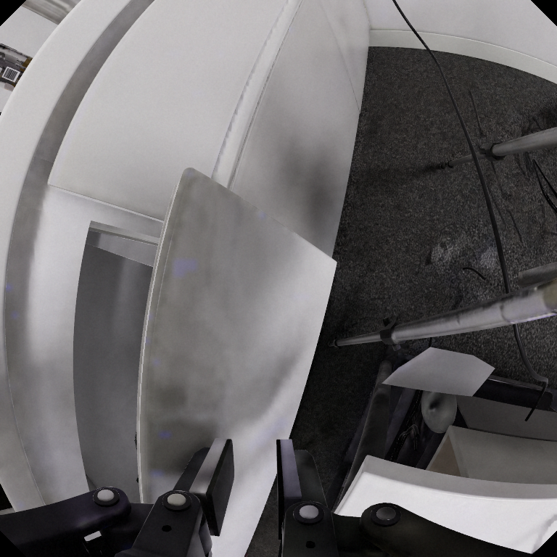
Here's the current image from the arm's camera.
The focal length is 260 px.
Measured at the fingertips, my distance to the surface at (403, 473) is 0.127 m.
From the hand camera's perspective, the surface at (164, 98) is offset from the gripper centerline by 0.236 m up.
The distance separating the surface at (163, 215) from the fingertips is 0.204 m.
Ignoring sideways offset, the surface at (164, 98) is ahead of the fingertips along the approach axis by 0.063 m.
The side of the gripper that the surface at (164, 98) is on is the left.
